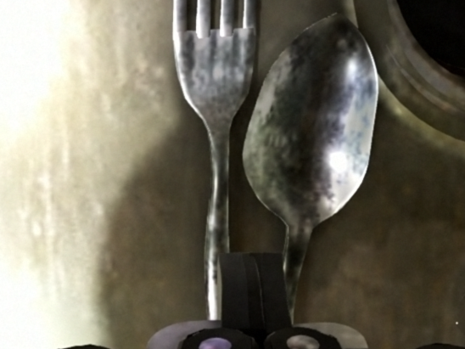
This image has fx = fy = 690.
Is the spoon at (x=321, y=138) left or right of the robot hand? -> right
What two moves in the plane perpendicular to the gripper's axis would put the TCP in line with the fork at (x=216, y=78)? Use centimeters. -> 0.8 centimeters to the left, 3.8 centimeters up
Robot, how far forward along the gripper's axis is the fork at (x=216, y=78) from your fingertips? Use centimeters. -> 6.3 centimeters
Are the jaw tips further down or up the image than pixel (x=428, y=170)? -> down
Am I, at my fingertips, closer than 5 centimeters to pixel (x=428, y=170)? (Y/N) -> N
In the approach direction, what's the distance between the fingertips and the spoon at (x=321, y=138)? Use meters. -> 0.066 meters
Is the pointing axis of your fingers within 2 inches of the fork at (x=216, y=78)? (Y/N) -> Y
